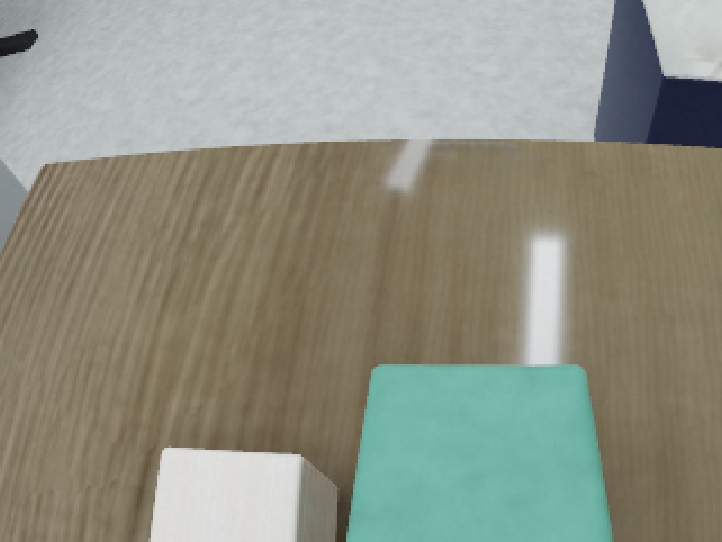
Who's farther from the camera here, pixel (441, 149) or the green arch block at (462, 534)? Pixel (441, 149)
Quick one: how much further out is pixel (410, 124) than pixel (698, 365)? 1104 mm
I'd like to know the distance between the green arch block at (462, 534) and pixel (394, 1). 1606 mm
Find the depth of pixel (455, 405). 73 mm
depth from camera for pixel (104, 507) 136 mm
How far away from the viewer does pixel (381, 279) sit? 154 mm
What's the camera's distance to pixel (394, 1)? 1490 mm
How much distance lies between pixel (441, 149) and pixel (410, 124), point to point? 1091 mm
